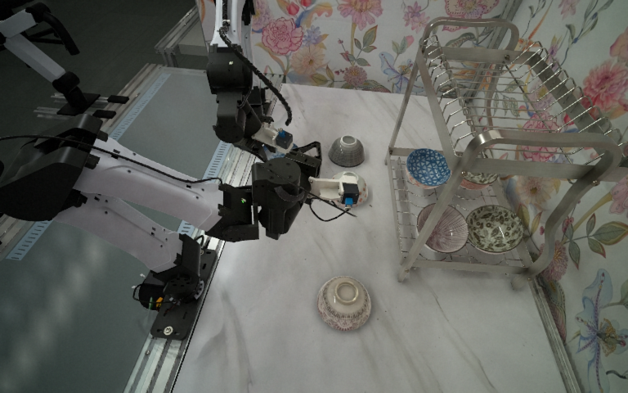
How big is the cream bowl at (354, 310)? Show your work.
Actual size ≈ 11.0 cm
Edges: (324, 284), (363, 323)
Apparent size = sqrt((363 - 324)^2 + (323 - 284)^2) = 55 px
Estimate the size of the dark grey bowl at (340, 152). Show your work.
Actual size ≈ 10.7 cm
Edges: (328, 151), (364, 151)
Apparent size = 364 - 328 = 36 px
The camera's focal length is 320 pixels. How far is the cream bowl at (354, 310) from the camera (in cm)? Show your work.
Distance = focal length * actual size / apparent size = 320 * 11.0 / 55 = 64.0 cm
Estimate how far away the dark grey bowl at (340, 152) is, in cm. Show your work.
Distance = focal length * actual size / apparent size = 320 * 10.7 / 36 = 95.1 cm
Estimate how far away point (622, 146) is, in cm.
59.3
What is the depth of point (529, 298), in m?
0.697
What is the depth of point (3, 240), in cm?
75.1
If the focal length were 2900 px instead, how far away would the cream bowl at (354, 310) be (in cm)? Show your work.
Distance = focal length * actual size / apparent size = 2900 * 11.0 / 55 = 580.0 cm
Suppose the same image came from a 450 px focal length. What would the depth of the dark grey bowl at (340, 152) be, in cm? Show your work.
Distance = focal length * actual size / apparent size = 450 * 10.7 / 36 = 133.8 cm
